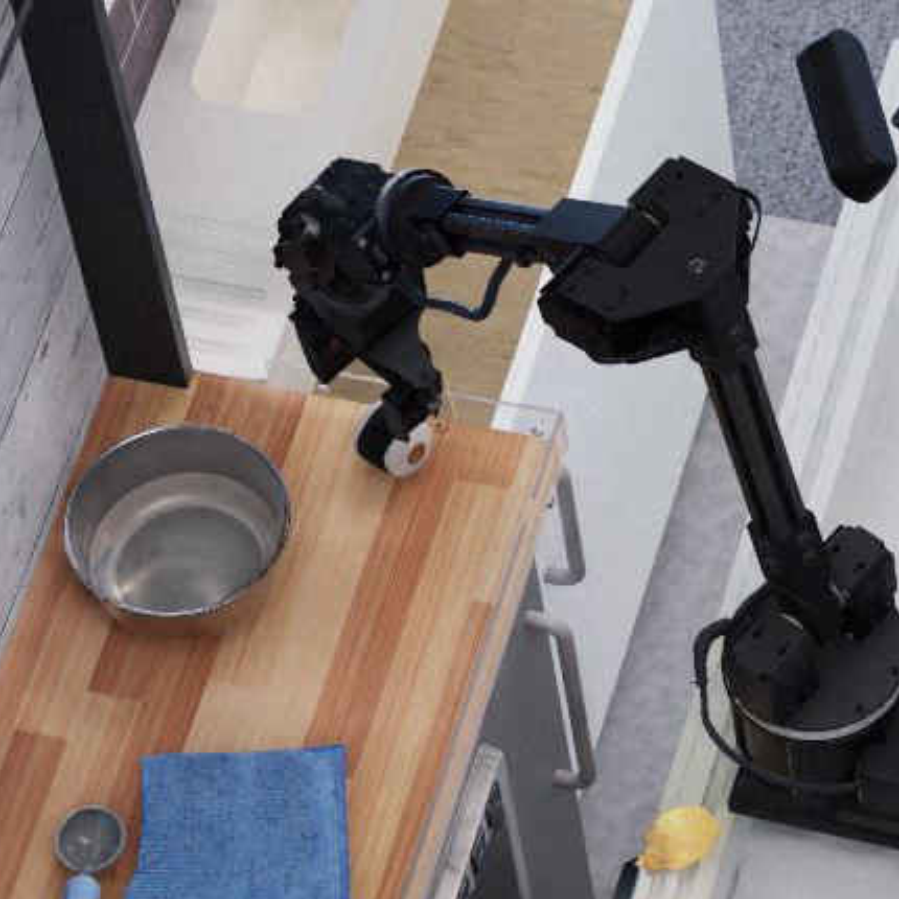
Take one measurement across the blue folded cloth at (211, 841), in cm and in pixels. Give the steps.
True size ≈ 10.8 cm
Opposite edges: (138, 844), (349, 837)
Size in pixels = √((349 - 138)² + (844 - 837)²) = 211 px
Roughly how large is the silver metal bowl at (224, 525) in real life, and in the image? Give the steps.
True size ≈ 12.1 cm
Opposite edges: (104, 605), (259, 449)
Size in pixels = √((259 - 104)² + (605 - 449)²) = 220 px
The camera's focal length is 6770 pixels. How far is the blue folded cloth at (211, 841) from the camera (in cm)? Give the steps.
Distance from the camera = focal length × true size / size in pixels = 6770 × 10.8 / 211 = 346.5 cm
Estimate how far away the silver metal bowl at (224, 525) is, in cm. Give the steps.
Distance from the camera = focal length × true size / size in pixels = 6770 × 12.1 / 220 = 372.4 cm
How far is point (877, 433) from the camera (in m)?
3.617
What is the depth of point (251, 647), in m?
3.536
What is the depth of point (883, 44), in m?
4.395
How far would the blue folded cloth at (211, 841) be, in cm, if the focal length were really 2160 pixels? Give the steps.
Distance from the camera = focal length × true size / size in pixels = 2160 × 10.8 / 211 = 110.6 cm
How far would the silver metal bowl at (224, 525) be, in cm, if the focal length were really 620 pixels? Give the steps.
Distance from the camera = focal length × true size / size in pixels = 620 × 12.1 / 220 = 34.1 cm
